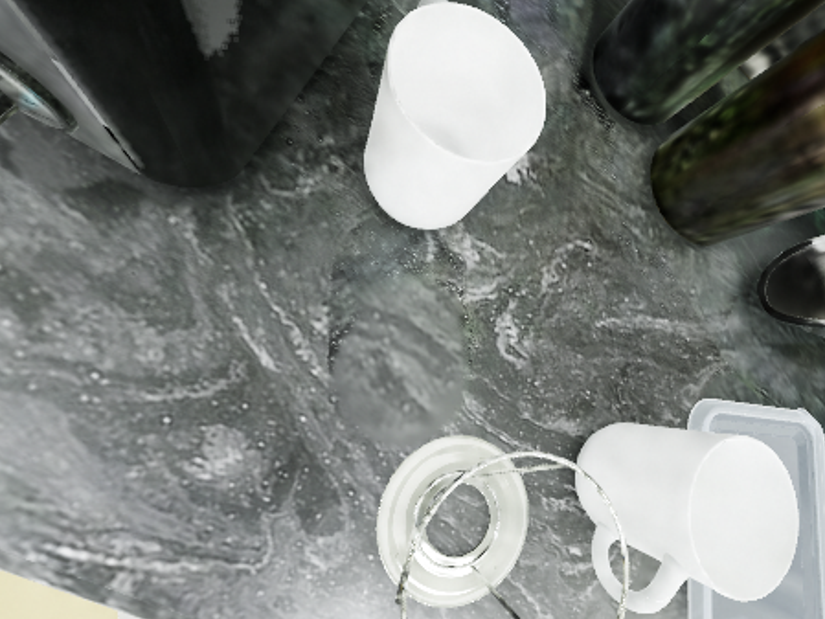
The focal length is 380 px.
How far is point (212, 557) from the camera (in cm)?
19.5
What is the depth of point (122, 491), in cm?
18.7
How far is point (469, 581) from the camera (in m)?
0.233
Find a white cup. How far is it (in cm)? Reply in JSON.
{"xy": [440, 122], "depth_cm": 25.1}
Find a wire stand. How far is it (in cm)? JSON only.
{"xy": [474, 573], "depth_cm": 23.4}
